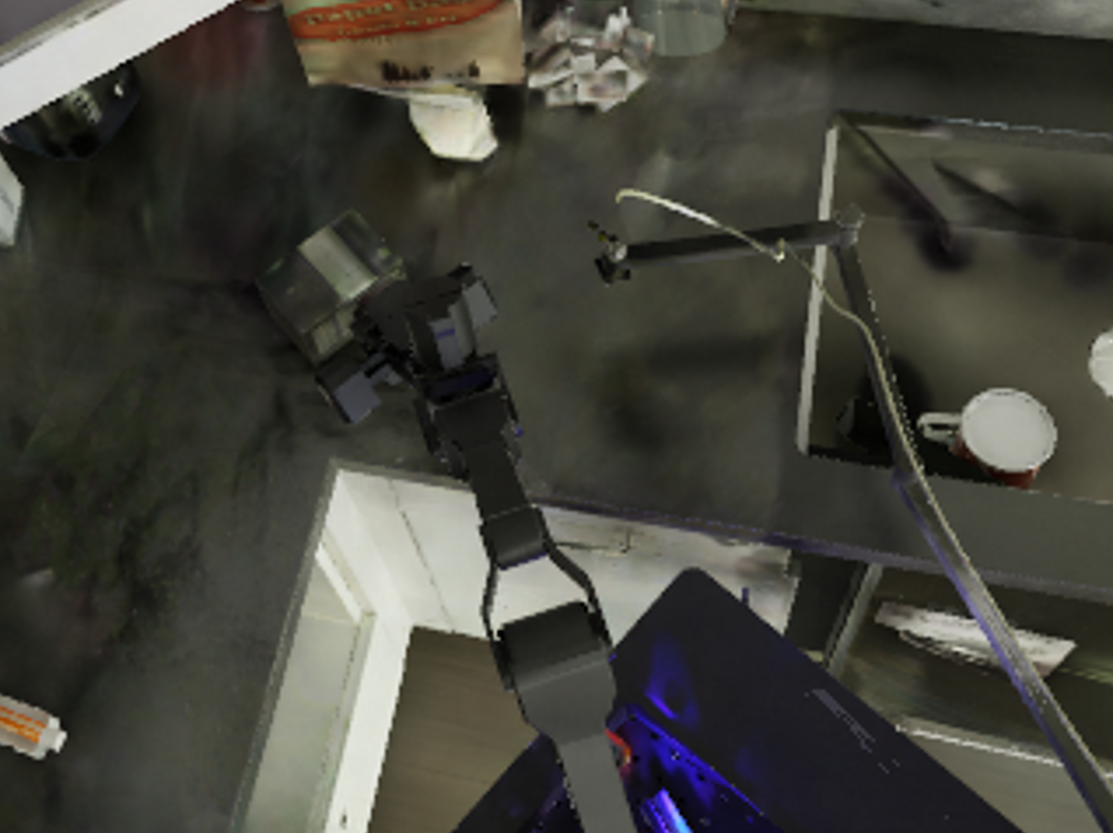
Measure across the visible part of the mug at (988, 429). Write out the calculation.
Actual span ~ 8.9 cm
Edge pixels: (969, 461), (1011, 392)
Apparent span = sqrt((1011 - 969)**2 + (461 - 392)**2) = 81 px
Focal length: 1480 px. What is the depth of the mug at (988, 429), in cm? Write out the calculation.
Distance = focal length * actual span / apparent span = 1480 * 8.9 / 81 = 162.6 cm
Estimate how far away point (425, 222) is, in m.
1.648
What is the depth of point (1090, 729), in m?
1.741
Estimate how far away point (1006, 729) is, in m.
1.832
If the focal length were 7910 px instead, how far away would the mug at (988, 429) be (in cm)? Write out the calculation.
Distance = focal length * actual span / apparent span = 7910 * 8.9 / 81 = 869.1 cm
